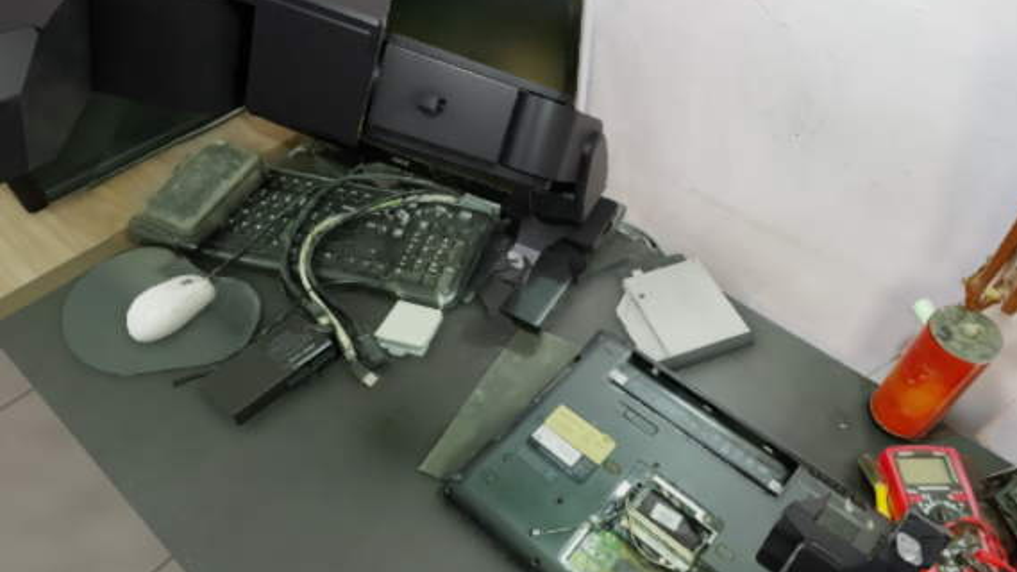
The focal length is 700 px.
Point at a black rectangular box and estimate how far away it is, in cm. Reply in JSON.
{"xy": [242, 392], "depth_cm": 72.2}
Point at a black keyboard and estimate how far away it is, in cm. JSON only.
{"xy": [426, 256], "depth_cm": 85.1}
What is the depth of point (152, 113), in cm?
96.7
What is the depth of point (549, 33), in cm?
69.5
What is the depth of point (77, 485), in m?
1.47
